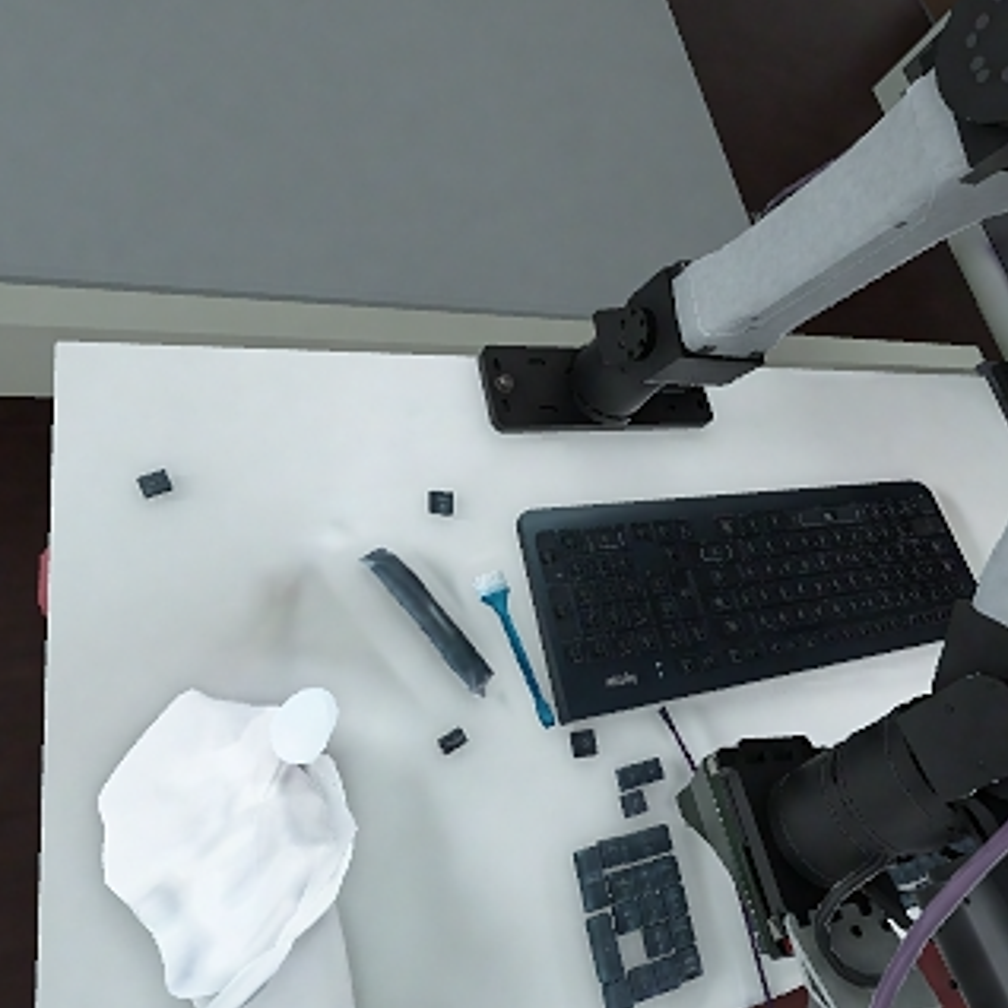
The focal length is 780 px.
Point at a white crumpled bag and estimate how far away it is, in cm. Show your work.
Location: (185, 854)
Edges: (205, 694), (253, 994)
Apparent size = √((253 - 205)² + (994 - 694)²) = 304 px
Physical size ≈ 14.2 cm
Distance = focal length · physical size / apparent size = 780 · 14.2 / 304 = 36.4 cm
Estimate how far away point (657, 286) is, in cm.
49.9
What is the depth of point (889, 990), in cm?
26.1
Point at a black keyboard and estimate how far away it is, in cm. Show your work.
Location: (787, 607)
Edges: (732, 495), (773, 680)
Apparent size = √((773 - 732)² + (680 - 495)²) = 189 px
Physical size ≈ 14.6 cm
Distance = focal length · physical size / apparent size = 780 · 14.6 / 189 = 60.3 cm
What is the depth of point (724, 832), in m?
0.433
